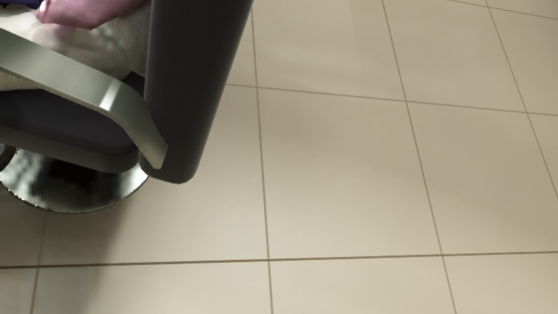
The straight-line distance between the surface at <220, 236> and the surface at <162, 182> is 0.7 ft.
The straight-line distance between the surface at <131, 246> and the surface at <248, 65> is 2.1 ft.
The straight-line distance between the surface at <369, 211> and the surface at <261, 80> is 1.7 ft.
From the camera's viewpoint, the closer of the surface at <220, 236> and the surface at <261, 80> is the surface at <220, 236>.
